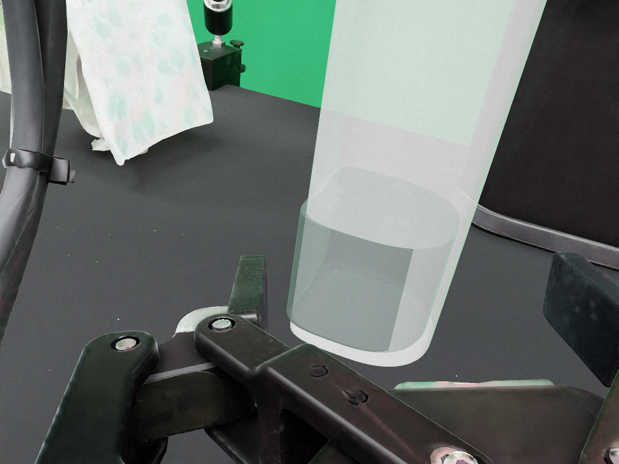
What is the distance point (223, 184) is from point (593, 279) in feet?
1.059

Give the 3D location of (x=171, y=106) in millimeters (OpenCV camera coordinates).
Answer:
(-107, -98, 416)

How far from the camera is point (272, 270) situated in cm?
33.7

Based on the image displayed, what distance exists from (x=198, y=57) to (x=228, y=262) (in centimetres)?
18.8

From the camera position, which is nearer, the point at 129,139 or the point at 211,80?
the point at 129,139

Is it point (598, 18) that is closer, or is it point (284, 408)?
point (284, 408)

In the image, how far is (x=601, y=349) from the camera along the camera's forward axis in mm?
133

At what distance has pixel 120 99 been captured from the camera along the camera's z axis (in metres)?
0.367

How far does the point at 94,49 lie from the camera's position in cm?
34.2

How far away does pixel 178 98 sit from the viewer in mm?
418

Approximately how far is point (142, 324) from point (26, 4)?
21.4 centimetres

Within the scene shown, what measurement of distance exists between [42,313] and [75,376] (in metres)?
0.209

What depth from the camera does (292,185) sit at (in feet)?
1.434

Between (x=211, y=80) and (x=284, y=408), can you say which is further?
(x=211, y=80)

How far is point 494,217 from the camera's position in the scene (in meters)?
0.402

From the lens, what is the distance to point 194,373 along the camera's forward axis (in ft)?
0.355

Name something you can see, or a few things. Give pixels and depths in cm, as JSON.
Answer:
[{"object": "translucent tank", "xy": [382, 270], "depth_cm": 24.3}]

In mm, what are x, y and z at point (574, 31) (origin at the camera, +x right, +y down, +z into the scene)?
(165, -125, 331)
